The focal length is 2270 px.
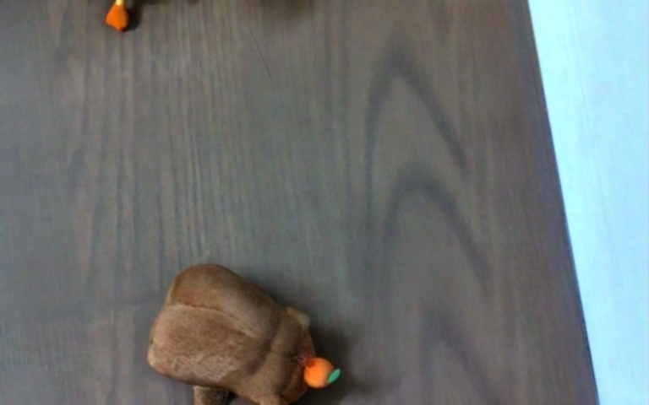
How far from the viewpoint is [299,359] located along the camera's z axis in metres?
1.530

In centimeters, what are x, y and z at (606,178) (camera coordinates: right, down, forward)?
(18.1, -1.5, 145.5)

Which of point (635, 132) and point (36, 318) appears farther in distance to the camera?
point (36, 318)

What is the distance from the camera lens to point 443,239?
161.1 centimetres

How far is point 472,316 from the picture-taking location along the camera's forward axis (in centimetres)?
159.7

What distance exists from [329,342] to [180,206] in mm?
145

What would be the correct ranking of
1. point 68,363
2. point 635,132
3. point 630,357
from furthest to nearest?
point 68,363 > point 630,357 > point 635,132

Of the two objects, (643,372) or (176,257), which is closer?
(643,372)

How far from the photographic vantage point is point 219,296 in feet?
4.969

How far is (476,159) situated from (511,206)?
0.042 meters

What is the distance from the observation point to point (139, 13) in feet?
5.405

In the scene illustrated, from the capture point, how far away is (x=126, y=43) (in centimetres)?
164.1

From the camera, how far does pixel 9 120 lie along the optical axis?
5.326 ft

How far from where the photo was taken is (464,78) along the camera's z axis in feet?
5.390

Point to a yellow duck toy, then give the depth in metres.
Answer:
[118, 19], 1.634 metres

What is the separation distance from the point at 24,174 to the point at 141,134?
0.088 m

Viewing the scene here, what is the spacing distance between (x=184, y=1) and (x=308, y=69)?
0.341 feet

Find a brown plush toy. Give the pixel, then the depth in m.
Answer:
[270, 346], 1.520 m

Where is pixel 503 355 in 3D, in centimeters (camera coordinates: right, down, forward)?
(12.5, 10.7, 159.1)
